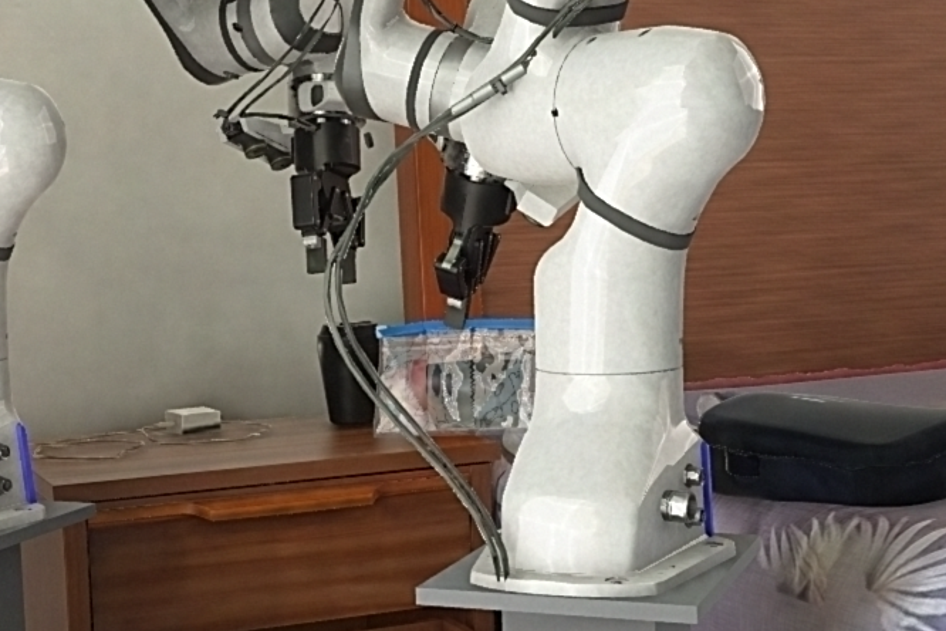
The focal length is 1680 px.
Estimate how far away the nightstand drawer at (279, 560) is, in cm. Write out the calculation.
Actual size ≈ 46.1 cm
Edges: (89, 581), (470, 541)
Size in the image = √((470 - 89)² + (581 - 541)²) = 383 px
Depth = focal length · actual size / size in the image = 1680 · 46.1 / 383 = 202.2 cm
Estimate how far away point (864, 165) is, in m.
2.499
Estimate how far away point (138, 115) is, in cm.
220.2
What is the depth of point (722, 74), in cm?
114.1
